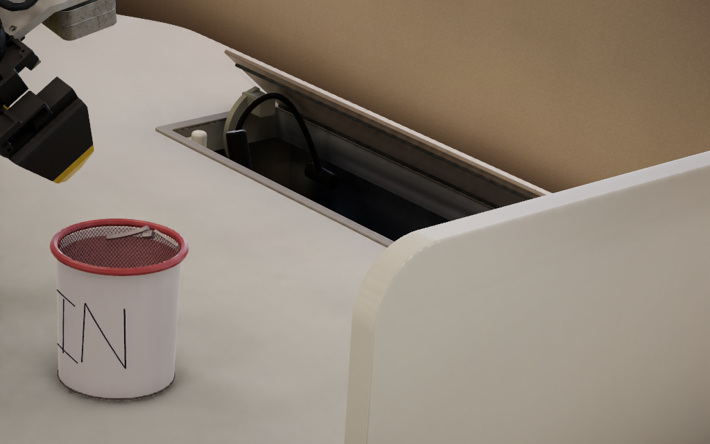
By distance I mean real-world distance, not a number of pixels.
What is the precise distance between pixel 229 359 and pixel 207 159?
1.292 feet

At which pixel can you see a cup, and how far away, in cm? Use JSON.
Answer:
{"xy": [123, 273], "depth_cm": 176.6}

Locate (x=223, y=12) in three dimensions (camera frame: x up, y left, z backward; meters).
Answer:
(0.198, 0.124, -2.560)

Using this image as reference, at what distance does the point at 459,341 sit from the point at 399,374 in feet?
0.150

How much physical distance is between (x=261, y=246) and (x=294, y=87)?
22.1 cm

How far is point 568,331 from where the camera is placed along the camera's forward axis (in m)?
1.617

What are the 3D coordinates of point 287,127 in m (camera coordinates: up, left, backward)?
(0.083, 0.059, -2.365)

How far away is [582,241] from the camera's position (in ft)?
5.244

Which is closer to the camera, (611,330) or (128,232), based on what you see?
(611,330)

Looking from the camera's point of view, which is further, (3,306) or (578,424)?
(3,306)

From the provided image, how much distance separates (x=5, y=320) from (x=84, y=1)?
0.270 metres

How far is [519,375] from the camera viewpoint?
1.602m

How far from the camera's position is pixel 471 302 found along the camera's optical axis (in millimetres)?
1554

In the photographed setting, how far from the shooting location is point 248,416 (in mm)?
1798

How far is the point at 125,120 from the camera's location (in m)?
2.322

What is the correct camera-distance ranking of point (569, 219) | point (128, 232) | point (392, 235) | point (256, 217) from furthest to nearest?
point (392, 235)
point (256, 217)
point (128, 232)
point (569, 219)

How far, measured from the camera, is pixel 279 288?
6.562 ft

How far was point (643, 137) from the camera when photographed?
2153 mm
